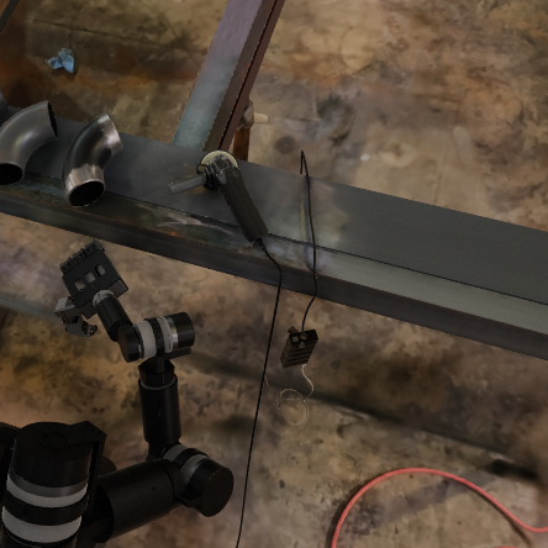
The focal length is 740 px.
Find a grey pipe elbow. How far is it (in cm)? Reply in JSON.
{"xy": [26, 127], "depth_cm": 200.7}
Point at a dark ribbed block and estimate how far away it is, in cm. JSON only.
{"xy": [295, 354], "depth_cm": 228.1}
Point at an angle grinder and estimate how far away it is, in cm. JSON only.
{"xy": [217, 173], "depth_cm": 189.3}
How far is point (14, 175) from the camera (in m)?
2.056
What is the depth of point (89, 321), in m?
3.162
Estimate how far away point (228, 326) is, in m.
3.090
